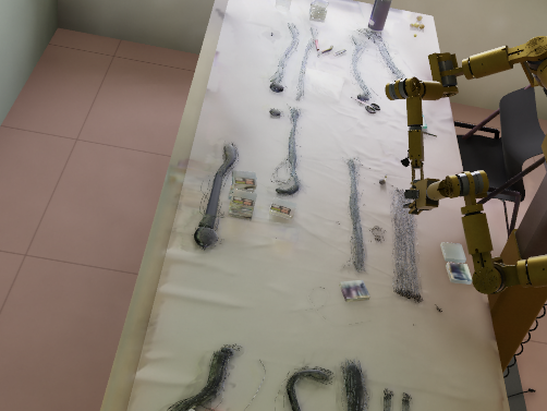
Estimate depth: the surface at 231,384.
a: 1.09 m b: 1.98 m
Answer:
b
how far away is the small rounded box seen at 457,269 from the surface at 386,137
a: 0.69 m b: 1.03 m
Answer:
a
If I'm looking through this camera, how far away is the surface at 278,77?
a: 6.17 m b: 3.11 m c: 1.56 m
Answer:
b
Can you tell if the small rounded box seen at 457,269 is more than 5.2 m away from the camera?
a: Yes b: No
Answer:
b
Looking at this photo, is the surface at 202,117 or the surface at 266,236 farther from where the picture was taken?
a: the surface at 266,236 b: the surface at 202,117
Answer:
b
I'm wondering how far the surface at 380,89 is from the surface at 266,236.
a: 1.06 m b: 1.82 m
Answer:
a
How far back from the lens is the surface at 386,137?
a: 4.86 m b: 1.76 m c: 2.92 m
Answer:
c
